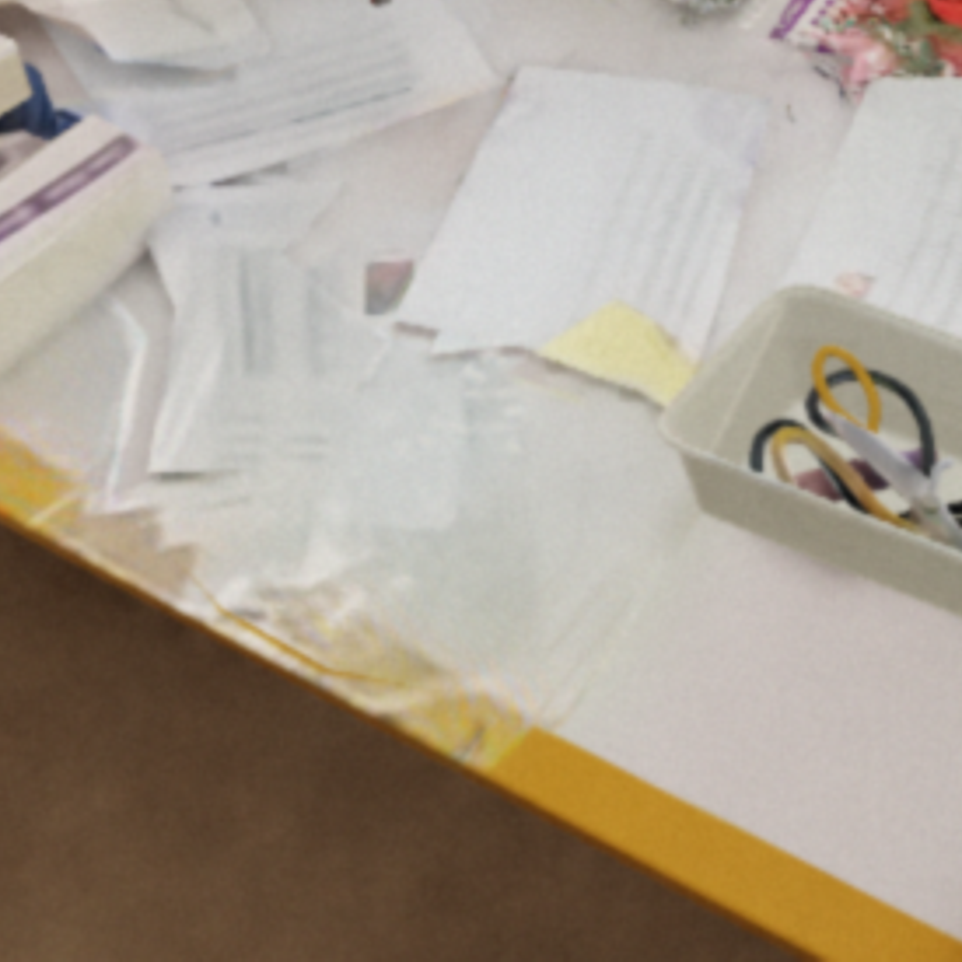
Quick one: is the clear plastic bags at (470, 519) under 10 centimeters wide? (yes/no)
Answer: No
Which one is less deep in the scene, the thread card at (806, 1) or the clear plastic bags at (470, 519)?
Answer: clear plastic bags
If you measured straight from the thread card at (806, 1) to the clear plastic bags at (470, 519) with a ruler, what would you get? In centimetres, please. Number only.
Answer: 58
